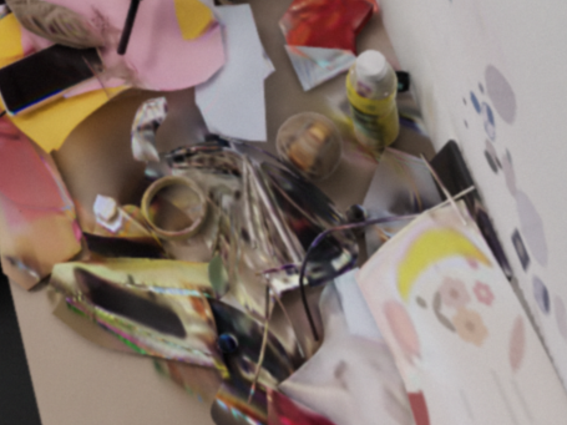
1. What's the additional depth of the yellow paper sheets at x=56, y=117 compared with the moon card at x=434, y=297 in feet?
0.7 feet
2. Guess how far the surface at x=380, y=292 is from the lens. (in feet)
4.3 feet
3. Compute the depth of the surface at x=312, y=393 in camera coordinates. (in feet)
4.3 feet
4. Can you tell how far the black phone at x=46, y=74 is from the camera in feet?
4.9 feet
5. How far does the camera sit from the orange-pink flat sheet at x=35, y=248 in feet?
4.7 feet
6. Using depth, how far is the surface at x=380, y=292 from the orange-pink flat sheet at x=35, y=248 in feet?
1.6 feet
